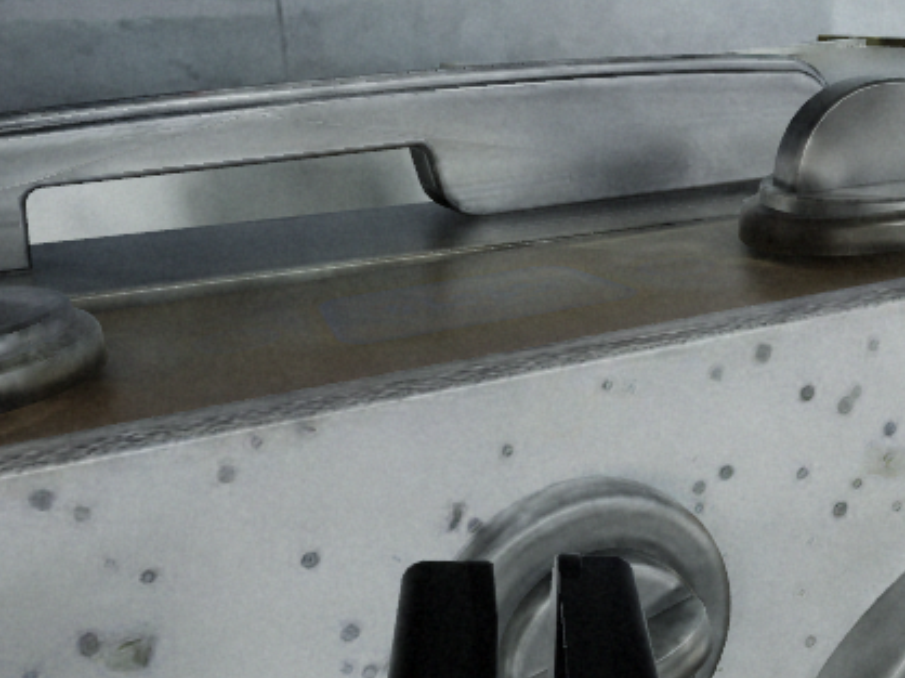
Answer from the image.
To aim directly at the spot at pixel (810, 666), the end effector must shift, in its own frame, down.
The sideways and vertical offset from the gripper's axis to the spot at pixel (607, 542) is 15 millimeters right and 36 millimeters down.
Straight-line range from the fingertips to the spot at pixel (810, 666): 139 millimeters.
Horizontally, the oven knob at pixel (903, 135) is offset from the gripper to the right.
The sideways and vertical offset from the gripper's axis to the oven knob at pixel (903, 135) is 83 millimeters right and 11 millimeters up.
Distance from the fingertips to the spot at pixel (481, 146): 225 millimeters.
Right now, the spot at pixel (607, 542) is 92 millimeters from the gripper tips.
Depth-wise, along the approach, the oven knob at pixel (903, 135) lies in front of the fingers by 172 millimeters.
